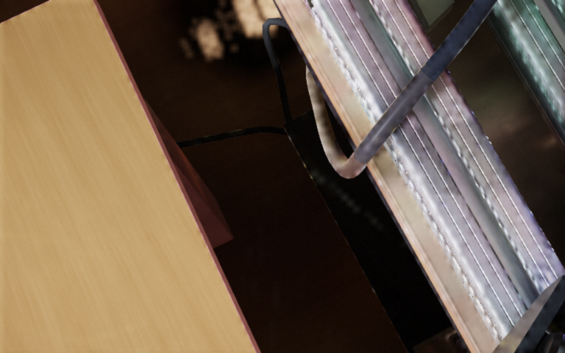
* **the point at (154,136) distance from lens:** 62.2 centimetres
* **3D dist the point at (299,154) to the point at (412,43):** 74.4 centimetres
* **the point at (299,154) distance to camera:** 126.1 centimetres
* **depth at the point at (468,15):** 48.8 centimetres
